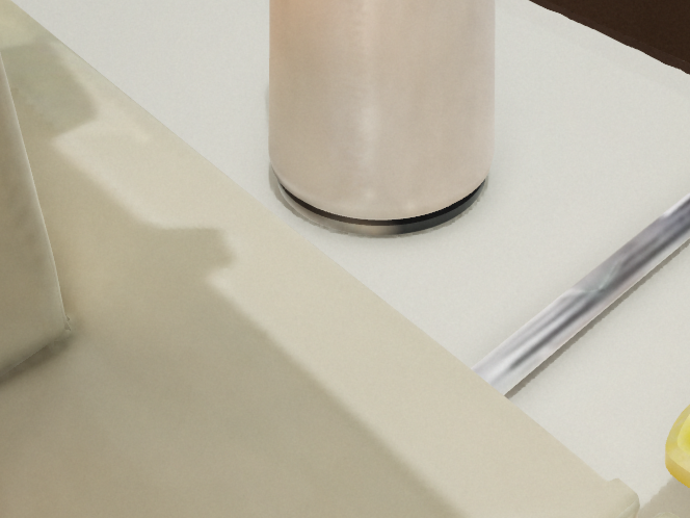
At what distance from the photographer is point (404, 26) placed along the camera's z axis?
10.88 inches

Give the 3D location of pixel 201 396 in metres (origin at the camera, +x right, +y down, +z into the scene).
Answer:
(-0.018, 0.017, 0.168)

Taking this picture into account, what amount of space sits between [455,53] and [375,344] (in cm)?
12.7

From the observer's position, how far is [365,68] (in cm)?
28.3

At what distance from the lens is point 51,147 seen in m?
0.21

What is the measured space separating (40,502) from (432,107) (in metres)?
0.16

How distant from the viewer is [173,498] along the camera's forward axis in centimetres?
15.6

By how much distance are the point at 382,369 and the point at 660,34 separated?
1.49m

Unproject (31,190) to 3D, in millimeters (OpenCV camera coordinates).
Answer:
(-38, -8, 160)

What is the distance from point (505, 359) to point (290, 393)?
0.360 ft

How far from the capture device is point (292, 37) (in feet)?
0.94

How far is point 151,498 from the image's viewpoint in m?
0.16

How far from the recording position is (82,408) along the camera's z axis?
0.547 feet

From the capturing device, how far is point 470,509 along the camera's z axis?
0.15 metres

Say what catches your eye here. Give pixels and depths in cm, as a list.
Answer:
- clear pen (552,334): 27.7 cm
